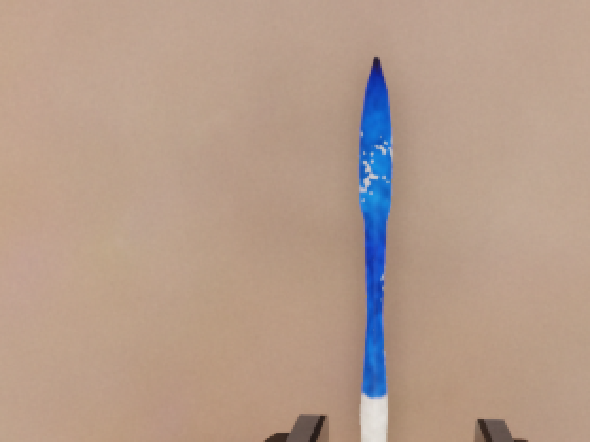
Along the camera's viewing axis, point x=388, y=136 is 20.1 cm out.
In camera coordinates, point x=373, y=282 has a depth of 20.4 cm.
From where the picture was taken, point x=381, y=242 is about 20.3 cm away.
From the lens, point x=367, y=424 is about 20.5 cm away.
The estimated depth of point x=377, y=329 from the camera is 20.4 cm.
